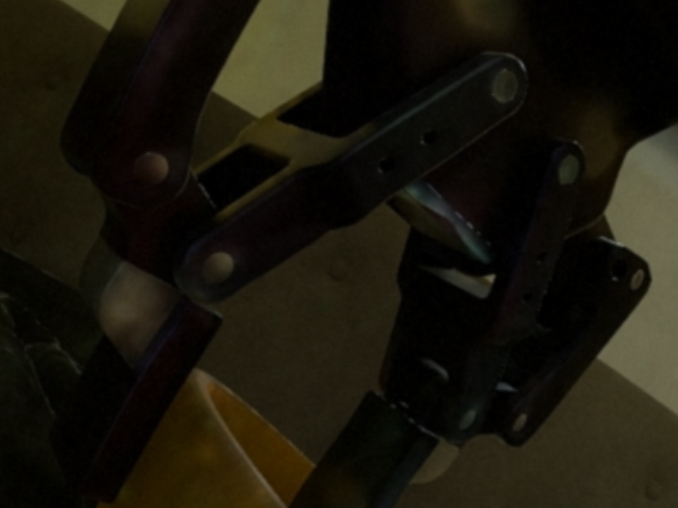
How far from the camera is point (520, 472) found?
1.737 feet

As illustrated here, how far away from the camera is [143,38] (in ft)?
0.31

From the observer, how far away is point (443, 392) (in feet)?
0.50

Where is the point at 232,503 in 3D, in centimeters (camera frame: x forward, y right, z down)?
(13.7, -2.2, 4.9)

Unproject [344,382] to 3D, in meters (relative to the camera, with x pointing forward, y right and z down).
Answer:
(0.542, 0.004, 0.098)

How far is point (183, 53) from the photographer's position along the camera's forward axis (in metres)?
0.09

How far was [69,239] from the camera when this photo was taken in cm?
56.1

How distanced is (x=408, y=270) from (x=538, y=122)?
0.151ft

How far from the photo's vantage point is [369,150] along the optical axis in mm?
110

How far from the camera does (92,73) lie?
0.11 m

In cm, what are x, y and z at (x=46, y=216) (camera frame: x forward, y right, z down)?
(57.3, -24.5, -3.8)

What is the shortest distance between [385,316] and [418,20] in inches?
17.92

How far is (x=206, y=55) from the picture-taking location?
0.10 meters

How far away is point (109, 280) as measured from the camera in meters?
0.10
